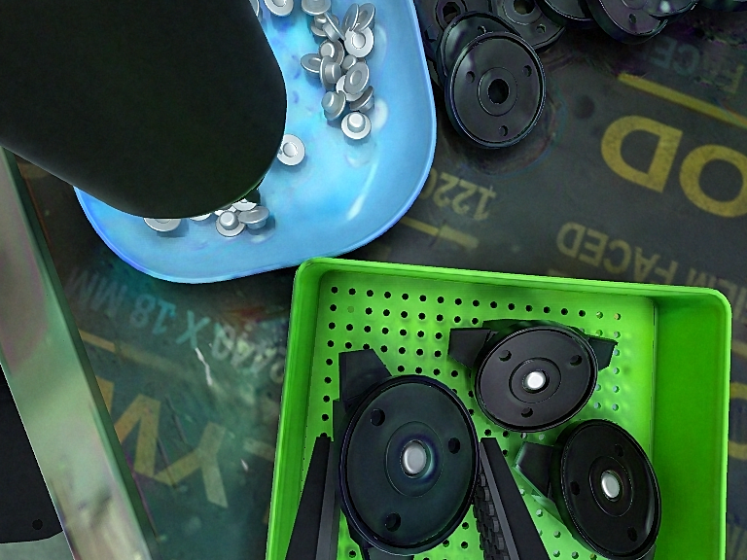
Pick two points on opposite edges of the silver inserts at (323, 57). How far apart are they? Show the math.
Real size ≈ 2.6 cm
Edge pixels: (302, 57), (363, 57)
Size in the image = 363 - 302 = 61 px
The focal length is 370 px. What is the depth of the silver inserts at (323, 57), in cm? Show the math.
Depth = focal length × real size / size in the image = 370 × 2.6 / 61 = 15.8 cm
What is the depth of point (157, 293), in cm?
16.3
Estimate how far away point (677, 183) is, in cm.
16.8
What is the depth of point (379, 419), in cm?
10.0
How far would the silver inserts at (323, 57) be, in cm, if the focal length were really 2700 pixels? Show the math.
Depth = focal length × real size / size in the image = 2700 × 2.6 / 61 = 115.1 cm
